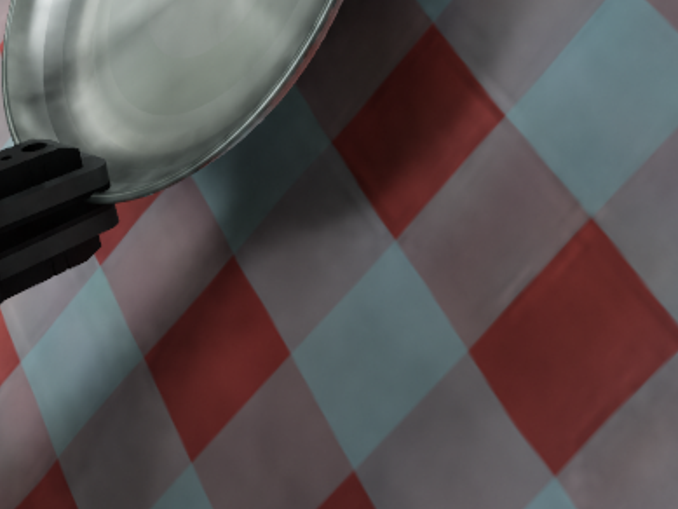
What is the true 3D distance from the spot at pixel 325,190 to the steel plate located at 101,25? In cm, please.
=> 8.3
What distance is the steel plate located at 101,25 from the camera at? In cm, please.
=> 46.5
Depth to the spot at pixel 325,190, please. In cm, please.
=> 43.7
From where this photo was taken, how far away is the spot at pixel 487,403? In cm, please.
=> 37.9
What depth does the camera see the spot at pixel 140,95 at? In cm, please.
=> 44.2
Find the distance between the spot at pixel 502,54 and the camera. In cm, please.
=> 41.0
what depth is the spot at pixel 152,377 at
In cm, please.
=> 46.1
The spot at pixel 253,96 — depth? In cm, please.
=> 40.8
